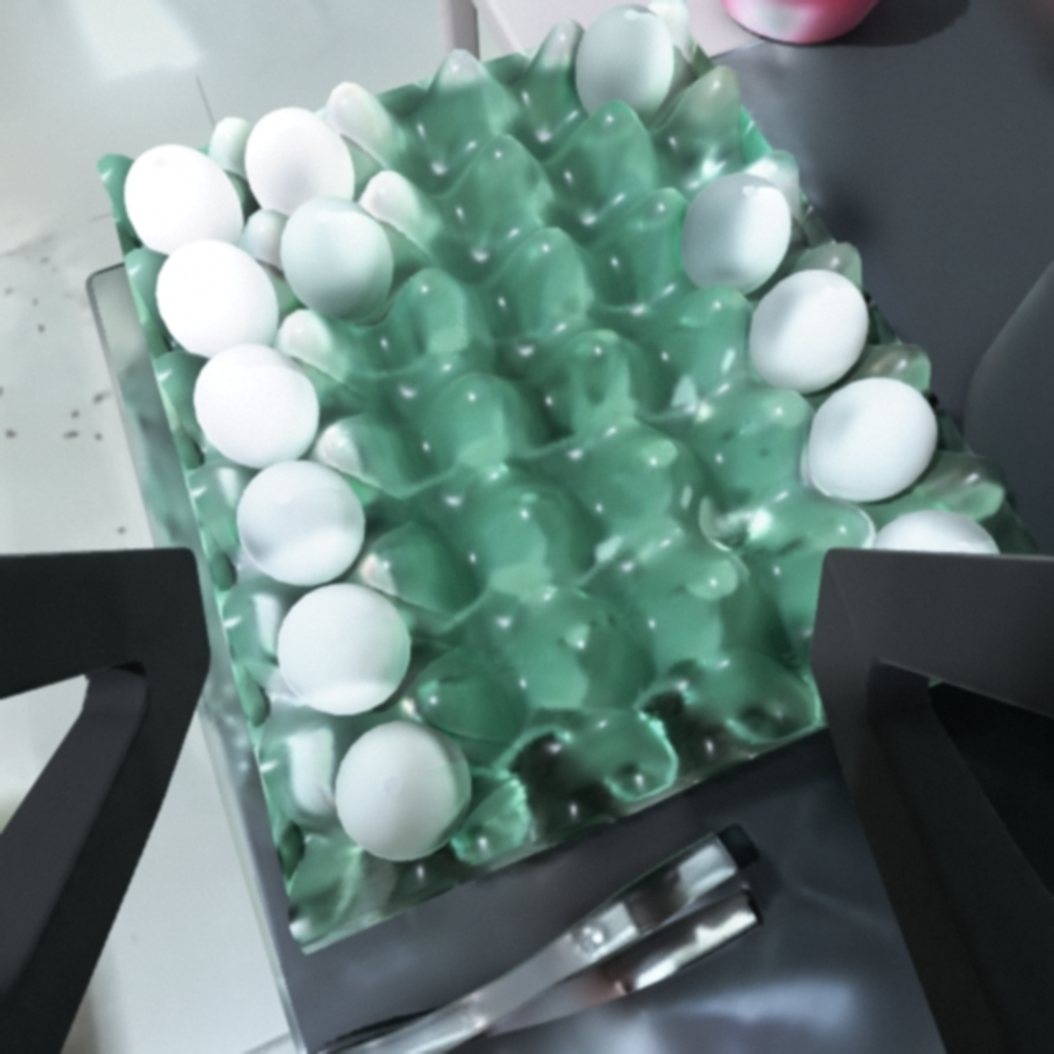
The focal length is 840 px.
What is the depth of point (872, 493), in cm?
29.9
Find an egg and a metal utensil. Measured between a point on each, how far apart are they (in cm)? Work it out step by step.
Egg: pixel (267, 417), depth ≈ 28.9 cm
Metal utensil: pixel (605, 929), depth ≈ 31.6 cm
Gap across the image ≈ 22.4 cm
Depth gap = 31.6 - 28.9 = 2.7 cm
Straight-line distance = sqrt(gap across the image^2 + depth gap^2) = sqrt(22.4^2 + 2.7^2) = 22.6 cm
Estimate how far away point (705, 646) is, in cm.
29.2
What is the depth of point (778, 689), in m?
0.27
